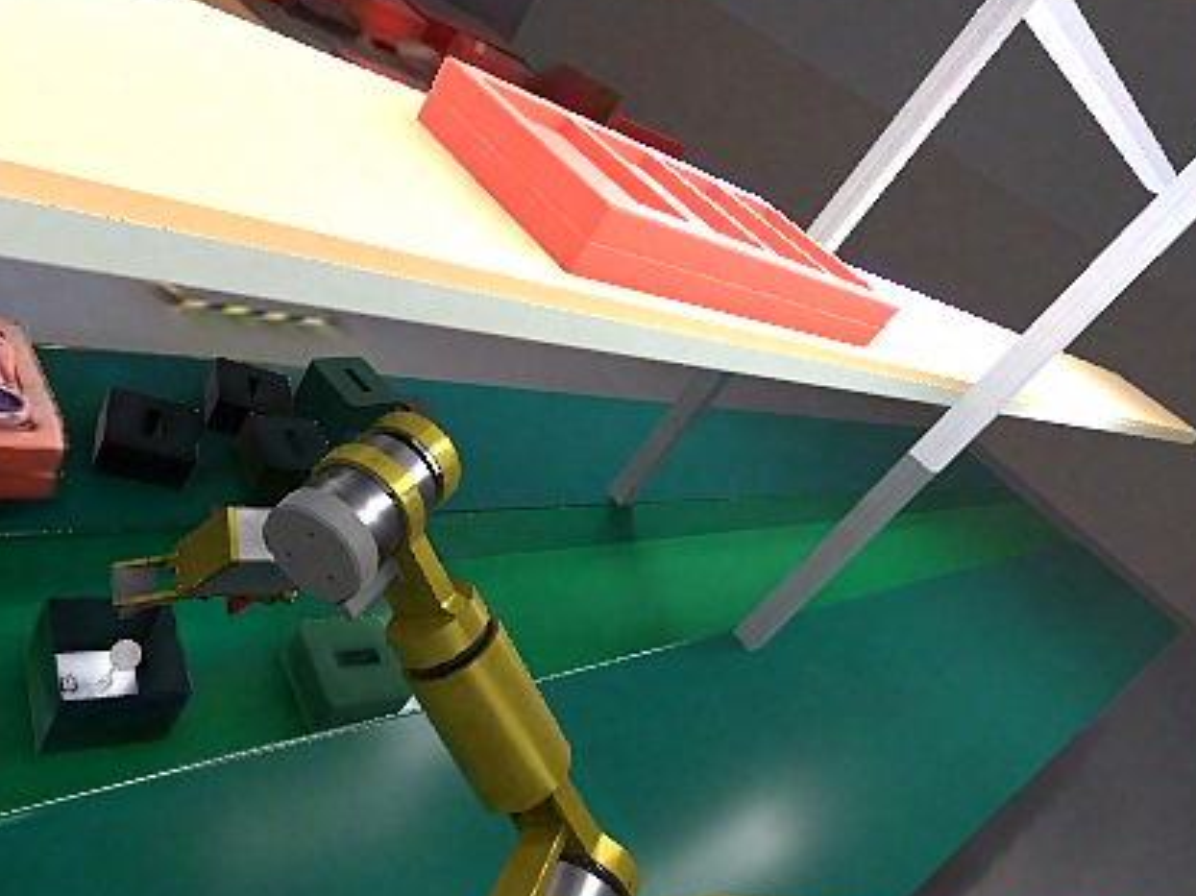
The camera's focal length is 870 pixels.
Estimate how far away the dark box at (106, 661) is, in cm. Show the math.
Actual size: about 12.9 cm
Opposite edges: (98, 596), (117, 745)
Size in pixels = sqrt((117 - 98)^2 + (745 - 596)^2) = 150 px
Distance = focal length * actual size / size in pixels = 870 * 12.9 / 150 = 74.8 cm
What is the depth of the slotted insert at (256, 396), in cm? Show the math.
Actual size: about 11.3 cm
Opposite edges: (204, 396), (290, 396)
Size in pixels = 290 - 204 = 86 px
Distance = focal length * actual size / size in pixels = 870 * 11.3 / 86 = 114.3 cm
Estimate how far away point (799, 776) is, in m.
1.202
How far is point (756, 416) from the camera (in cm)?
240.1
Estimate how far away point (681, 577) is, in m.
1.490
